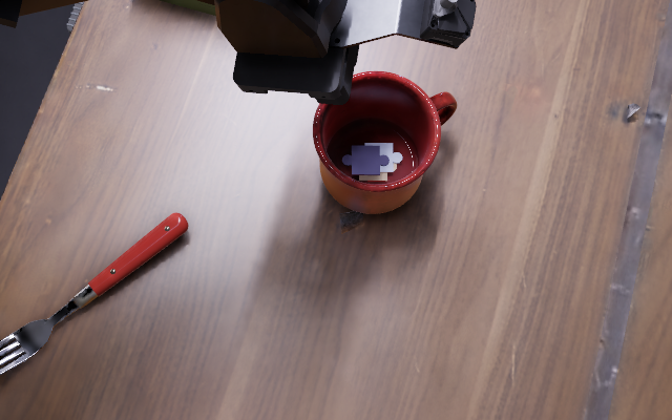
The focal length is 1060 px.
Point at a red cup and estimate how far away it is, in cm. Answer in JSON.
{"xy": [407, 120], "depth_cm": 80.9}
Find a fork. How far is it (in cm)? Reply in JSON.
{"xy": [39, 333], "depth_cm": 78.6}
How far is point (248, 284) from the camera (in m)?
0.803
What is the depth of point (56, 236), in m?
0.810
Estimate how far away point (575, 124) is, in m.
0.844
